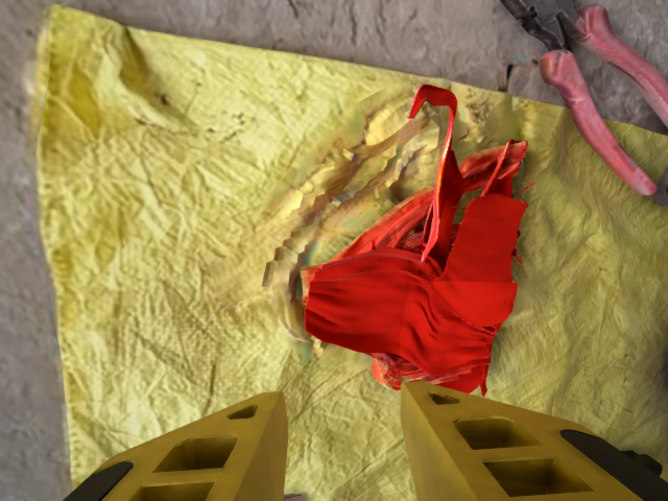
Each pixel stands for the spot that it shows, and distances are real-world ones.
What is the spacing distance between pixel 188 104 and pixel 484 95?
158 mm

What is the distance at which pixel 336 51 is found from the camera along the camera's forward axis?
19.5cm

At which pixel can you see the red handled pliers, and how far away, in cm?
(645,77), 23.4 cm

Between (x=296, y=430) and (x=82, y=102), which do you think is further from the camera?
(x=296, y=430)

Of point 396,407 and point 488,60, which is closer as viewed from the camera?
point 488,60

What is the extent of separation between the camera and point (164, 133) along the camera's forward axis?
0.162 meters

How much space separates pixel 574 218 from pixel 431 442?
234 mm

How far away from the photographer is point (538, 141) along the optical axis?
0.222 meters

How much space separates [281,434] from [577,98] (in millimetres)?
255

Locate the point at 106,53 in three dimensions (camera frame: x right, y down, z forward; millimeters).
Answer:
(-94, -82, 152)

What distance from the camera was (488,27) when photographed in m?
0.213

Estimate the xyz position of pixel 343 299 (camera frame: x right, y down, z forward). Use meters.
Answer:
(0.005, 0.026, 0.193)

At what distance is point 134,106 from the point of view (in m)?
0.157

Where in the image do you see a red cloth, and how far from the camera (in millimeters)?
[340,293], 191 millimeters

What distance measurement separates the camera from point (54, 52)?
0.146m

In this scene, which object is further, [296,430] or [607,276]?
[607,276]

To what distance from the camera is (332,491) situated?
0.230 metres

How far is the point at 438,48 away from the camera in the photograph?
0.684ft

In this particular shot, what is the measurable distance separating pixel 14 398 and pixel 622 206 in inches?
15.69
